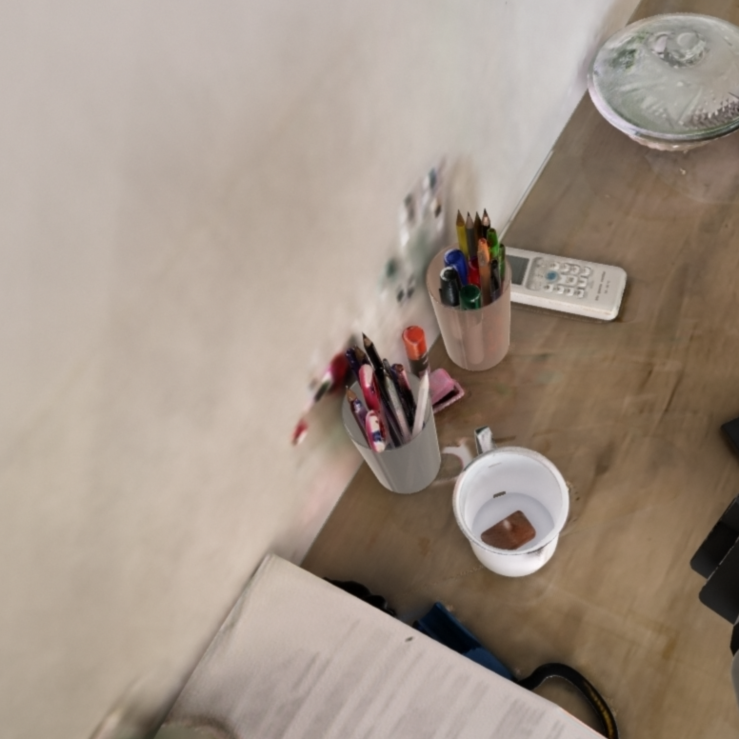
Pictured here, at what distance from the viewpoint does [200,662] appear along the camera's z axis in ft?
1.929

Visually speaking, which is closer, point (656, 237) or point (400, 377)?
point (400, 377)

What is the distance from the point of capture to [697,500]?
2.179 feet

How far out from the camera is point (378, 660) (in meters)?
0.565

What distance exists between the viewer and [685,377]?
2.359 ft

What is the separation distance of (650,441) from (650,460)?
18 millimetres

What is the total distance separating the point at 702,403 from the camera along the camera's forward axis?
27.73 inches

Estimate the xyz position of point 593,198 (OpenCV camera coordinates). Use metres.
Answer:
(0.236, -0.179, 0.833)

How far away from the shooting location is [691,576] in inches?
25.04

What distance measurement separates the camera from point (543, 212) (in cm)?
83.6

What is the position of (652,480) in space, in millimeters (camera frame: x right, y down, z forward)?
(246, 96, 680)

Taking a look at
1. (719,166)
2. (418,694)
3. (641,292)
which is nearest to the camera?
(418,694)

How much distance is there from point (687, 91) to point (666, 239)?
0.461ft

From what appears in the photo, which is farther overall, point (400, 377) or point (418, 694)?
point (400, 377)

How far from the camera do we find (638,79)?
786mm

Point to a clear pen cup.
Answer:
[484,350]

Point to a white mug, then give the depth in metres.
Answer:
[528,477], 0.647 metres

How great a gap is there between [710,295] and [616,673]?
0.366m

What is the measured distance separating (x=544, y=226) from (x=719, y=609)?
453 mm
